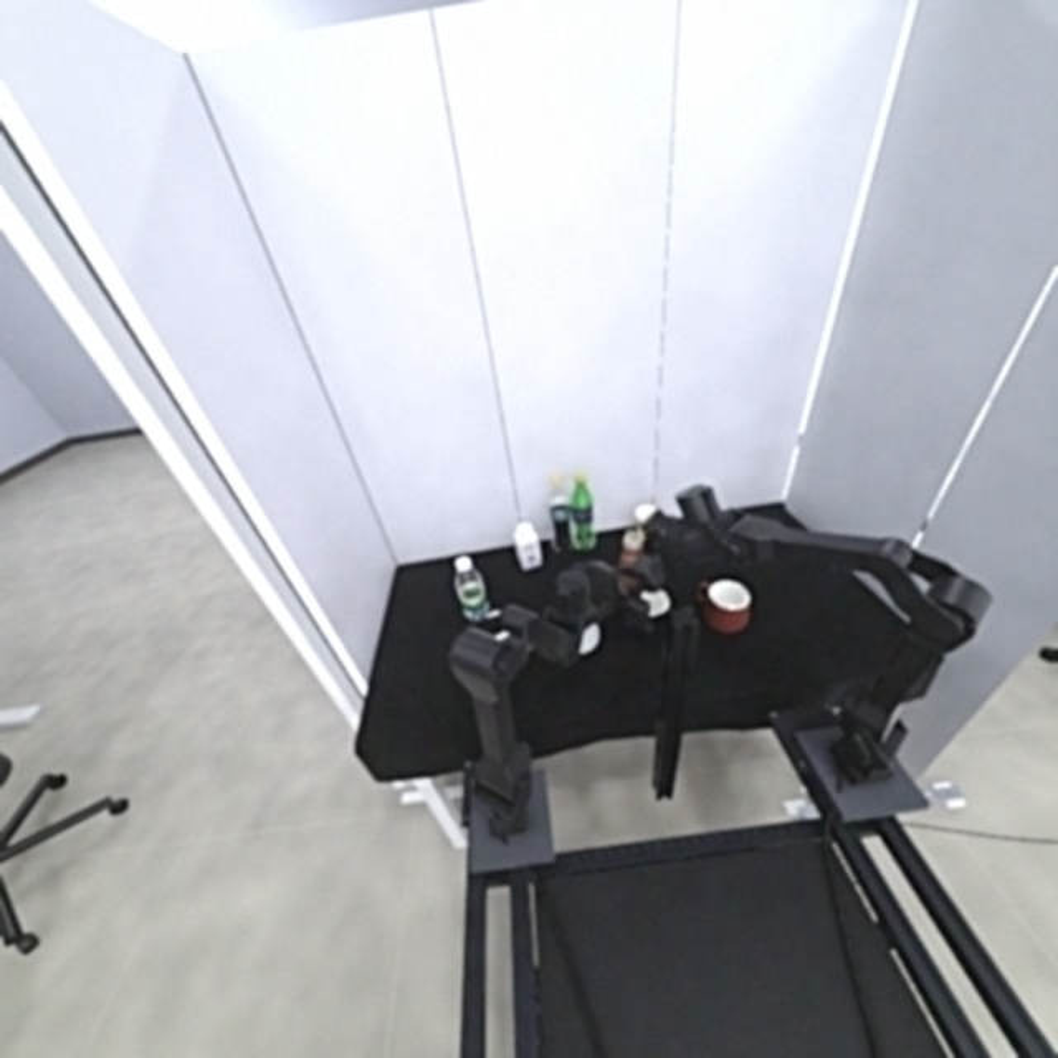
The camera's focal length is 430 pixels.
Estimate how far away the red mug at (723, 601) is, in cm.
95.1
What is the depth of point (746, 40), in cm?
74.8
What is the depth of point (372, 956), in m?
1.174
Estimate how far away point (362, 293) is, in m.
0.913
